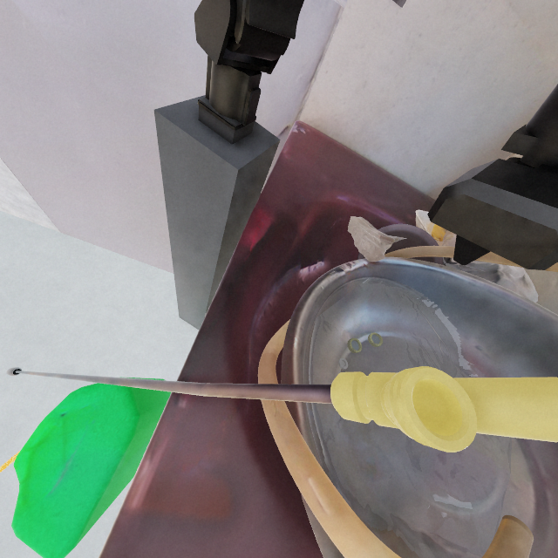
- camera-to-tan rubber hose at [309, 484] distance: 10.2 centimetres
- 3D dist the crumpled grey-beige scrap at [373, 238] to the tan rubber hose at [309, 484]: 26.9 centimetres
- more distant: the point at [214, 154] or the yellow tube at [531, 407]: the point at [214, 154]
